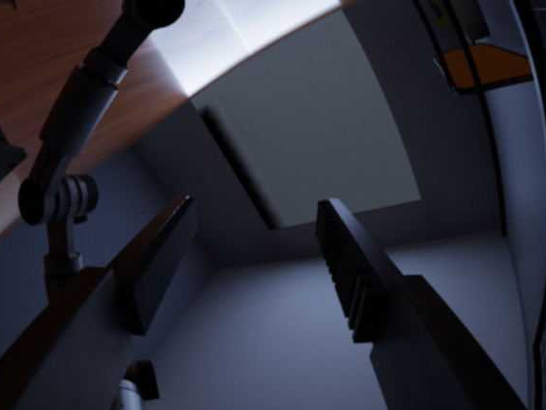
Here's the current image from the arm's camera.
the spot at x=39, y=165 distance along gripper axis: 0.196 m
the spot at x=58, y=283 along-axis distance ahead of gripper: 0.188 m
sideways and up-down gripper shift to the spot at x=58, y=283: 0.279 m left, 0.164 m down
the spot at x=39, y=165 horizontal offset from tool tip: 0.268 m left
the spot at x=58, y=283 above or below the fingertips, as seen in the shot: below
